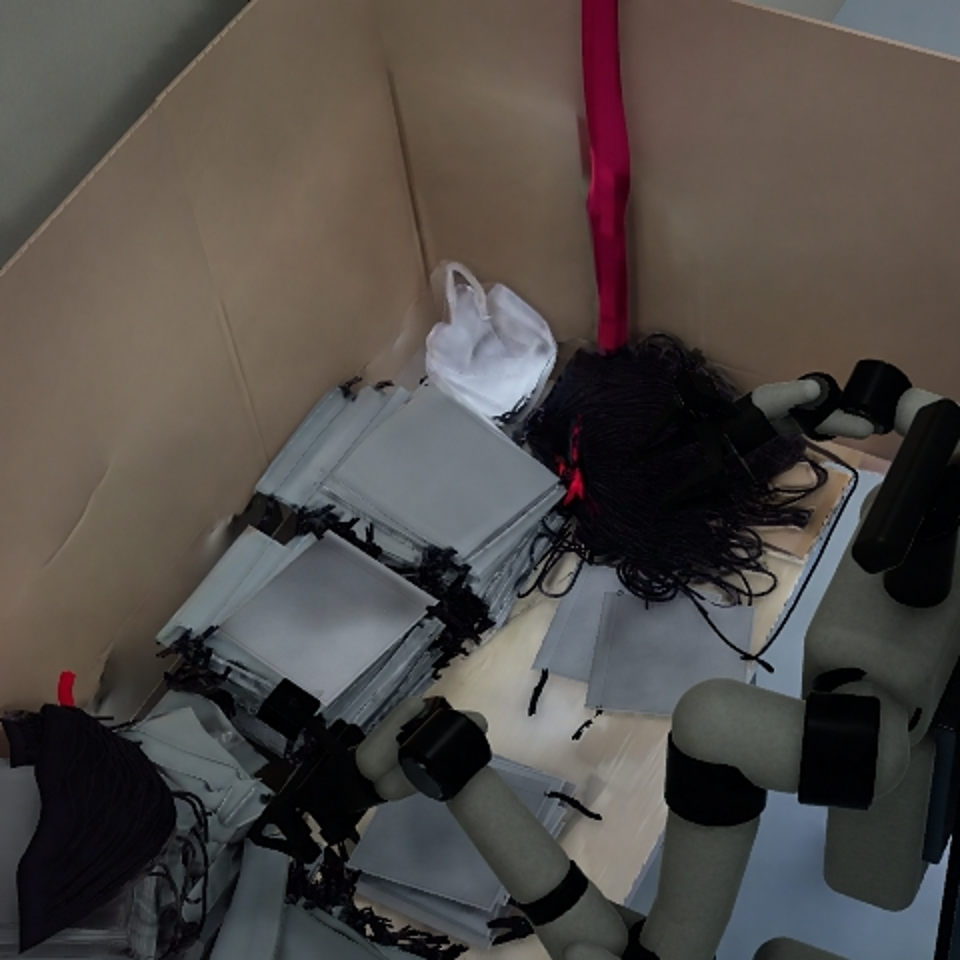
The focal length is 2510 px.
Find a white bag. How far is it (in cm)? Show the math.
Pixel: (499, 377)
Endpoints: (444, 314), (542, 387)
Span in the image = √((542 - 444)² + (387 - 314)²) = 122 px
Real span ≈ 14.5 cm
Depth = focal length · real span / span in the image = 2510 · 14.5 / 122 = 298.3 cm
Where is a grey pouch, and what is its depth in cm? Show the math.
Pixel: (659, 663)
Endpoints: (594, 652), (747, 670)
Span in the image = √((747 - 594)² + (670 - 652)²) = 154 px
Real span ≈ 16.9 cm
Depth = focal length · real span / span in the image = 2510 · 16.9 / 154 = 275.4 cm
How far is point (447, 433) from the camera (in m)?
2.825
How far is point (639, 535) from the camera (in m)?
2.806
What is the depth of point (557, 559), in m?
2.827
